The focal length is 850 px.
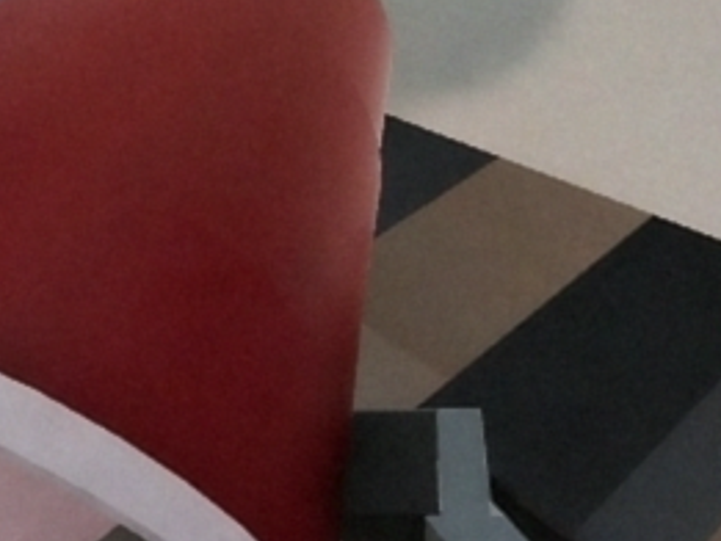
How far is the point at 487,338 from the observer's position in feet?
6.781

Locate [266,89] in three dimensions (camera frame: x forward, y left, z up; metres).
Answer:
(0.105, 0.012, 0.023)

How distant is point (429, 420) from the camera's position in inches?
3.78

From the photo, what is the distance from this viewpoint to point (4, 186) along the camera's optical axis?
0.072 meters

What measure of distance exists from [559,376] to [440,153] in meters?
0.497

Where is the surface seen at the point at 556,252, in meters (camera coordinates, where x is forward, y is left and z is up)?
(1.657, -0.388, 0.038)

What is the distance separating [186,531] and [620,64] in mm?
239

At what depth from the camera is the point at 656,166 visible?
278 mm

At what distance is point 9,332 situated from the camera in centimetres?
6.3

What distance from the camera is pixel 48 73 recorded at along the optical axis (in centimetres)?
8.8

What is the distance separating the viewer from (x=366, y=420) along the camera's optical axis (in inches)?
3.80

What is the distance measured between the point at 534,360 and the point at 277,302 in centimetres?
52.4

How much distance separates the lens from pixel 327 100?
117 millimetres

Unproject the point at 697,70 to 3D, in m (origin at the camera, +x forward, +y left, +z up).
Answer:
(0.243, -0.101, 0.060)

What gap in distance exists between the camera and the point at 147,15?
0.104 metres
